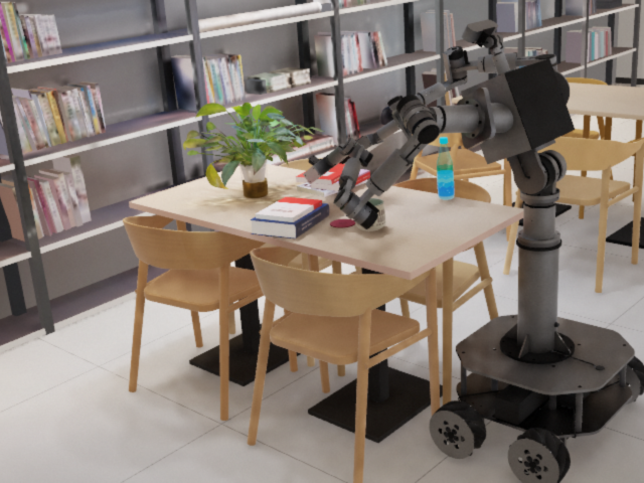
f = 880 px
Roughly how far is the water bottle at (442, 173) from the chair at (345, 328) in the actual scene? Round it.
=> 2 feet
depth of the point at (480, 412)
Round it.
=> 10 feet or so.
Work out how far the blue book at (280, 228) is from the point at (480, 412). Round it.
=> Approximately 3 feet.
